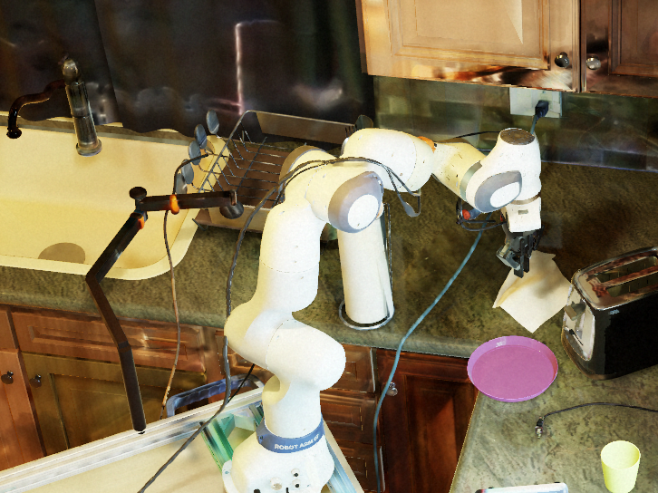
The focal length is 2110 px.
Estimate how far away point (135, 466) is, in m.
4.32
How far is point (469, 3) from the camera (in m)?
4.08
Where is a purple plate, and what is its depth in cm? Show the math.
Location: (505, 381)
Opposite edges: (466, 369), (557, 369)
Apparent span = 557 - 466 = 91 px
Physical span ~ 18.5 cm
Distance from the camera = focal length * physical span / apparent span = 2110 * 18.5 / 91 = 429.0 cm
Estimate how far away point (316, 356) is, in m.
3.92
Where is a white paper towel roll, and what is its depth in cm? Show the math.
Location: (366, 265)
Opposite edges: (340, 266), (388, 261)
Apparent span = sqrt((388 - 340)**2 + (266 - 261)**2) = 48 px
Physical span ~ 10.0 cm
Distance from the camera = focal length * physical span / apparent span = 2110 * 10.0 / 48 = 439.6 cm
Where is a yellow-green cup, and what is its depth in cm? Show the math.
Location: (619, 478)
Opposite edges: (602, 467), (637, 467)
Apparent span = 637 - 602 = 35 px
Physical span ~ 6.6 cm
Distance from the camera = focal length * physical span / apparent span = 2110 * 6.6 / 35 = 397.9 cm
